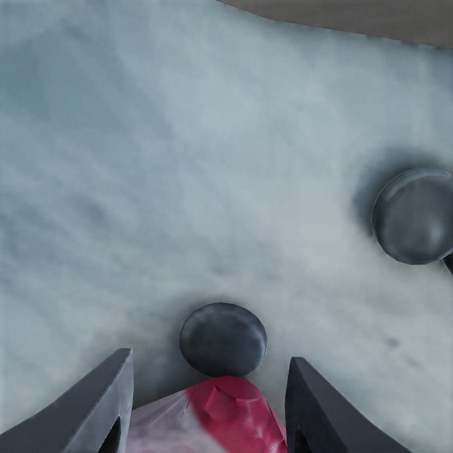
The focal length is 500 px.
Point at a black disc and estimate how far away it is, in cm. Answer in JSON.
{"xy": [228, 352], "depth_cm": 12.5}
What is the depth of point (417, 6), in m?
0.089
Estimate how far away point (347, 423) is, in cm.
7.8
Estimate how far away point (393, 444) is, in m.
0.072
